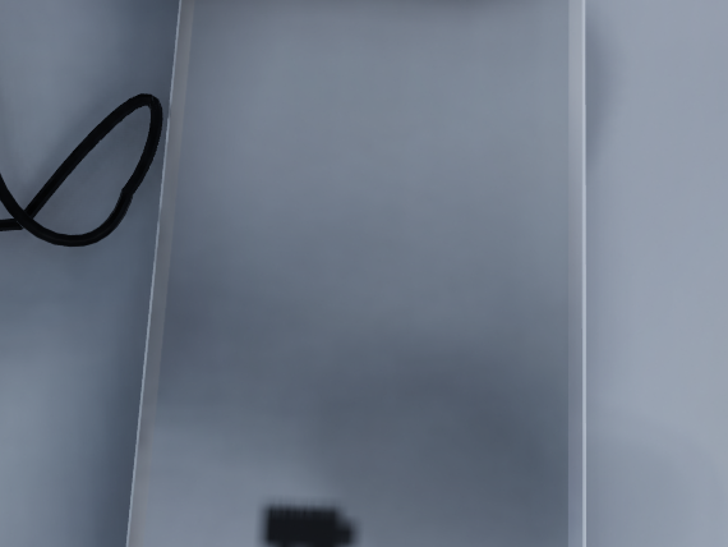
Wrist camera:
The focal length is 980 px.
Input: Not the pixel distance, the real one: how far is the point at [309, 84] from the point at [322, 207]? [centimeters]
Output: 1.9 cm
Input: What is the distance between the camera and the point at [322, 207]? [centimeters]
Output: 13.9 cm
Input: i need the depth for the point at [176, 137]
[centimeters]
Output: 14.3 cm
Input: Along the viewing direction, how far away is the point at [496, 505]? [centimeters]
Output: 12.8 cm
